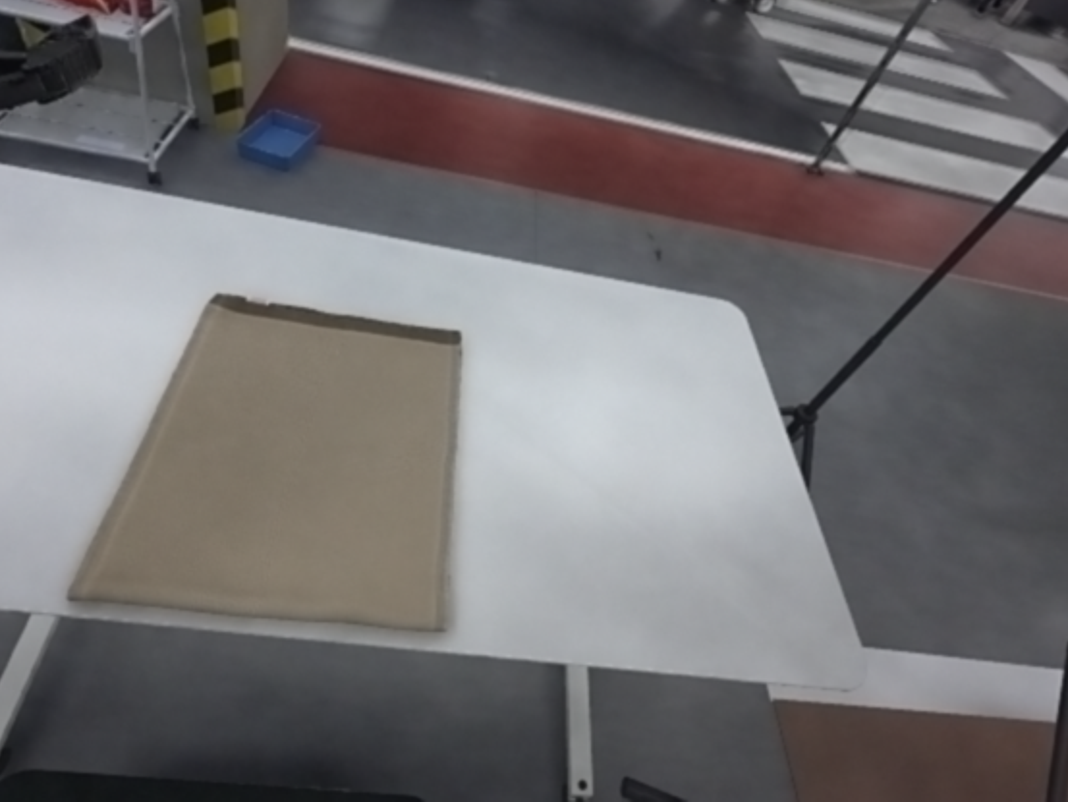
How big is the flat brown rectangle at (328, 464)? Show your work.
True span ≈ 33.2 cm
Edge pixels: (139, 446), (453, 476)
Span in pixels = √((453 − 139)² + (476 − 446)²) = 315 px
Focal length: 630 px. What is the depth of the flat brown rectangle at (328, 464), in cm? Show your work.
Depth = focal length × true span / span in pixels = 630 × 33.2 / 315 = 66.4 cm
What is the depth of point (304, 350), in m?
0.786
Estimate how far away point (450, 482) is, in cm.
70.7
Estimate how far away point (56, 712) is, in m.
1.128
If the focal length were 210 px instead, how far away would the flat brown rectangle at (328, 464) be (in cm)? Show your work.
Depth = focal length × true span / span in pixels = 210 × 33.2 / 315 = 22.1 cm
